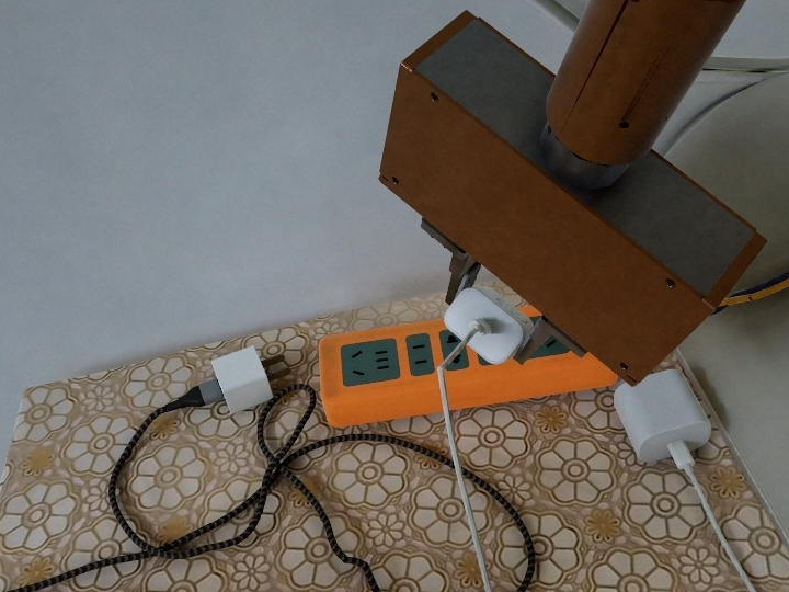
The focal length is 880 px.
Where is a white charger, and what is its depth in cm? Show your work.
Location: (493, 332)
Edges: (455, 297), (518, 347)
Span in pixels = √((518 − 455)² + (347 − 297)²) = 80 px
True span ≈ 4.3 cm
Depth = focal length × true span ÷ span in pixels = 880 × 4.3 ÷ 80 = 47.3 cm
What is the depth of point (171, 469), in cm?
53.8
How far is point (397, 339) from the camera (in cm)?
56.4
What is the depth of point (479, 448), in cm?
53.6
